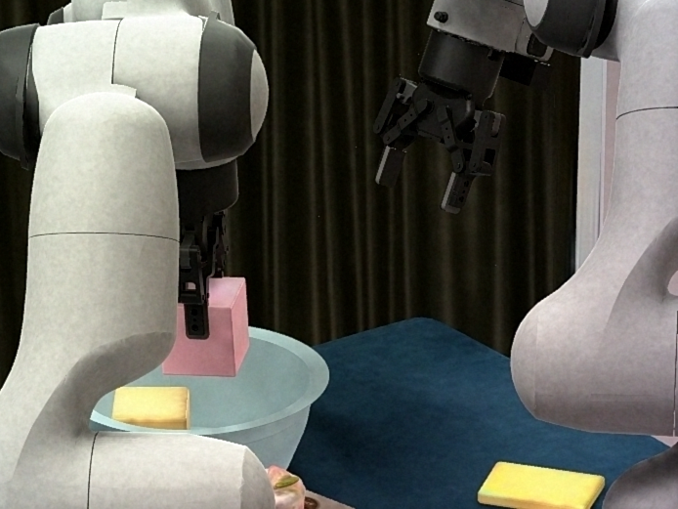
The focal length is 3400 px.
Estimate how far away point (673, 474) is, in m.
2.67
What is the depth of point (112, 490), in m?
2.41
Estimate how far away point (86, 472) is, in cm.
241.3
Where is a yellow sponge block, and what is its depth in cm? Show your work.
Position in the image: (538, 484)
Opposite edges: (484, 481), (596, 497)
Size in the image = √((596 - 484)² + (497 - 481)²) = 113 px
Actual size ≈ 10.6 cm
Distance = focal length · actual size / size in the image = 3400 · 10.6 / 113 = 318.9 cm
